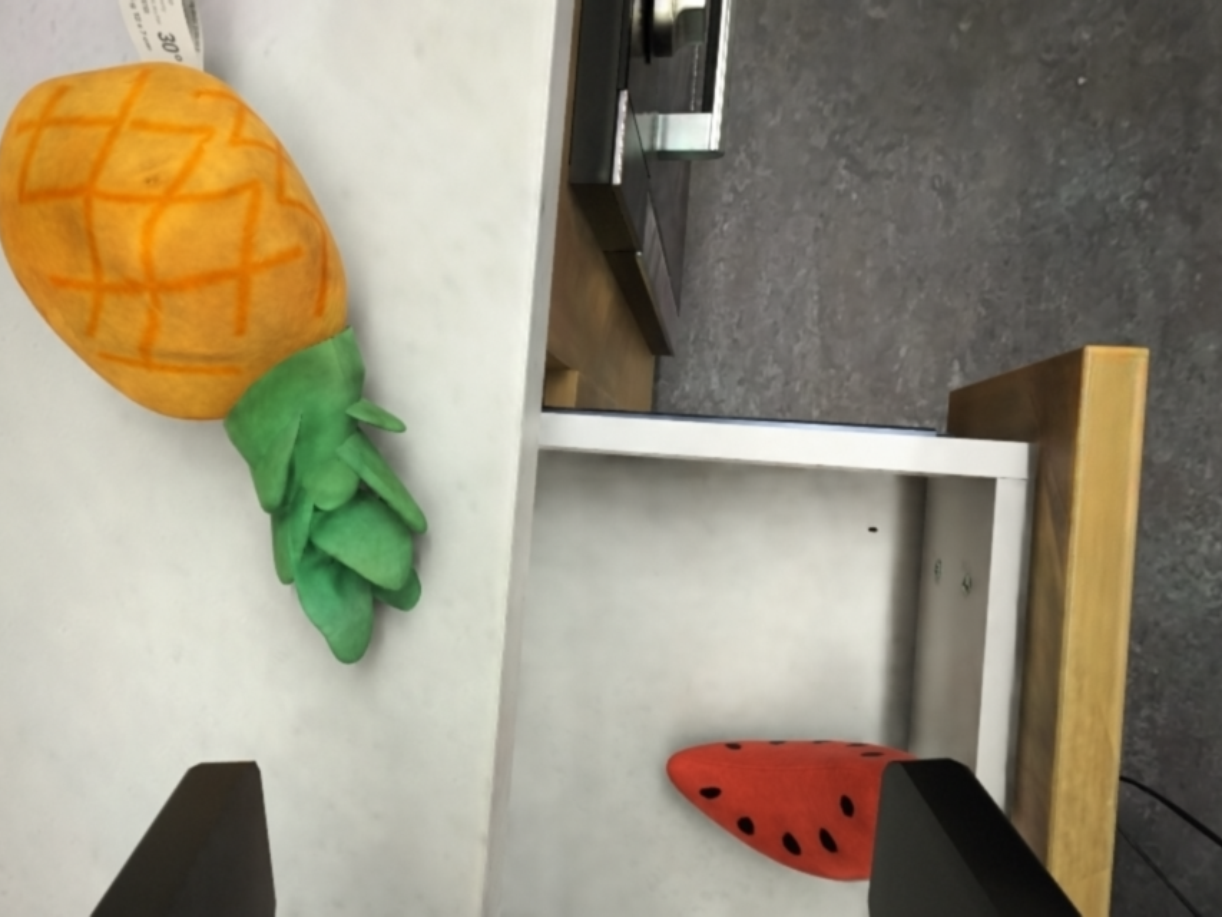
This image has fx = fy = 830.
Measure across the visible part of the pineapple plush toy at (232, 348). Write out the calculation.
Physical span ≈ 16.1 cm
Edges: (67, 74), (385, 603)
Span in pixels = sqrt((385 - 67)^2 + (603 - 74)^2) = 617 px
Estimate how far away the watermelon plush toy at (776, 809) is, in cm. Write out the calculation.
Physical span ≈ 5.0 cm
Edges: (762, 853), (799, 741)
Span in pixels = sqrt((799 - 762)^2 + (853 - 741)^2) = 118 px
Distance = focal length * physical span / span in pixels = 830 * 5.0 / 118 = 35.2 cm
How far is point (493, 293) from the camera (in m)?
0.259
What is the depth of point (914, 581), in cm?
38.3
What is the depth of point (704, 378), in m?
1.106
